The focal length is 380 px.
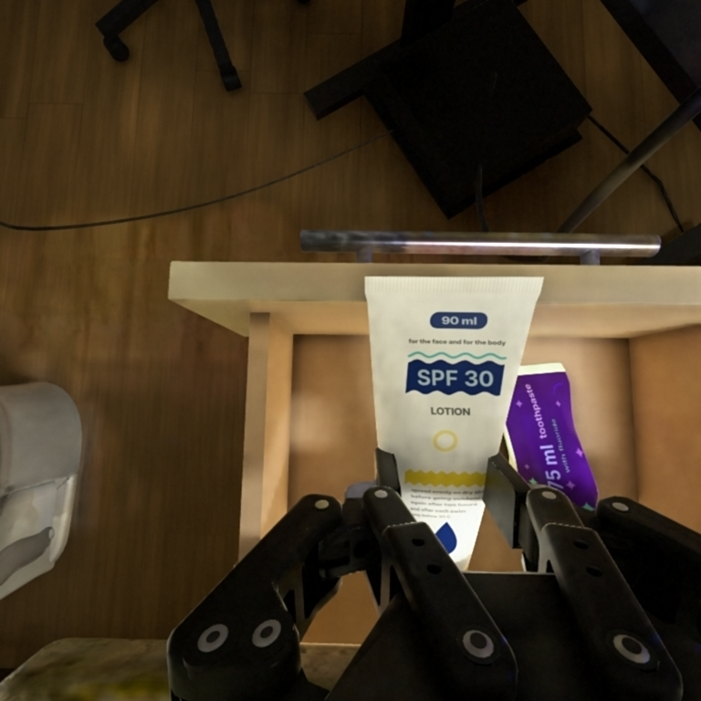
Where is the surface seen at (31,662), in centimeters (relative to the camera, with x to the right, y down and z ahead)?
(-10.8, 10.6, 12.9)

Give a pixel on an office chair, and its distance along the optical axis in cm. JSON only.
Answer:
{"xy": [130, 15], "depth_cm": 97.0}

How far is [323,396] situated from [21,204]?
1214 millimetres

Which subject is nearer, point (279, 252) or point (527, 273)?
point (527, 273)

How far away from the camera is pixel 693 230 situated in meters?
0.920

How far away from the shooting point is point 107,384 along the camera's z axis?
37.59 inches

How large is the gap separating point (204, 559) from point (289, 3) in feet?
4.906

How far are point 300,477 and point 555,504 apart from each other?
174mm

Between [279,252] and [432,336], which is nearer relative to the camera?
[432,336]

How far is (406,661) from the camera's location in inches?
2.66

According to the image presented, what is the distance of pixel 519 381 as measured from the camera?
251mm

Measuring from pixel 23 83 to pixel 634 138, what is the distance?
167.0cm

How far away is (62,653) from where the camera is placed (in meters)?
0.132

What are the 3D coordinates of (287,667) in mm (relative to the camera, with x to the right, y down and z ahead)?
(-11, 56, 67)

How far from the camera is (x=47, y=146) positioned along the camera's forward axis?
40.41 inches

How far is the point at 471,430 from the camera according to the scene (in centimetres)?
14.5

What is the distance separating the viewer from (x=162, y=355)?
0.961 meters

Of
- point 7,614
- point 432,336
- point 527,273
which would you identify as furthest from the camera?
point 7,614

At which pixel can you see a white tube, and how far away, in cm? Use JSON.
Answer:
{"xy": [458, 363], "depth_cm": 13.7}
